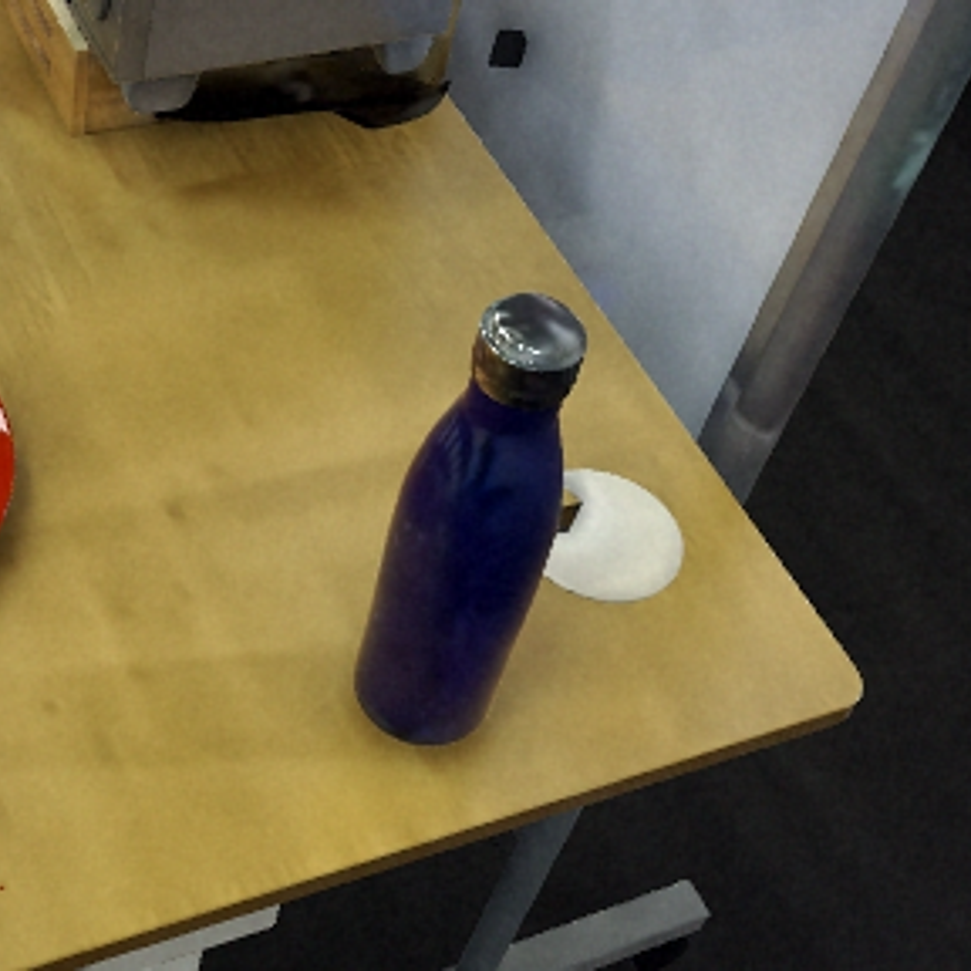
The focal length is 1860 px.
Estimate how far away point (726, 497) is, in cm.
104.7
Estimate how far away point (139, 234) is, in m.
1.12
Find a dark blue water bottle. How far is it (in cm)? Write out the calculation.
Location: (406, 682)
Edge pixels: (384, 543), (538, 589)
Apparent span = √((538 − 384)² + (589 − 543)²) = 161 px
Physical span ≈ 7.1 cm
Distance from the camera = focal length × physical span / apparent span = 1860 × 7.1 / 161 = 82.0 cm
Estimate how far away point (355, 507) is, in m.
1.00
